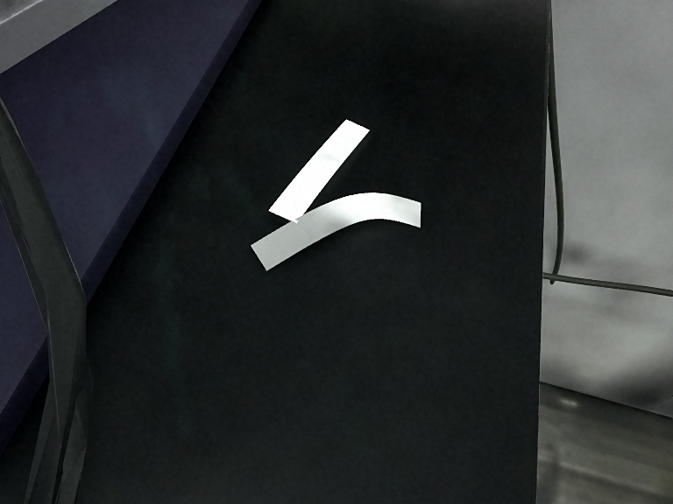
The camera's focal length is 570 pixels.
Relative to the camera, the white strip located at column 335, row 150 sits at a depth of 0.212m.
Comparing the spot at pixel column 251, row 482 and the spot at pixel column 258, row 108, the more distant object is the spot at pixel column 258, row 108.
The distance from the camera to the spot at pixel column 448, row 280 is 0.187m.
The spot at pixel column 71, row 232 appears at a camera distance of 0.170m.
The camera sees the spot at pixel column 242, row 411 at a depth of 0.156m.
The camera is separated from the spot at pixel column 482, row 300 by 0.184m.
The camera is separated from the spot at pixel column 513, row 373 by 0.170m.
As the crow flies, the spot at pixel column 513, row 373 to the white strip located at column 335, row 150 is 0.100m.
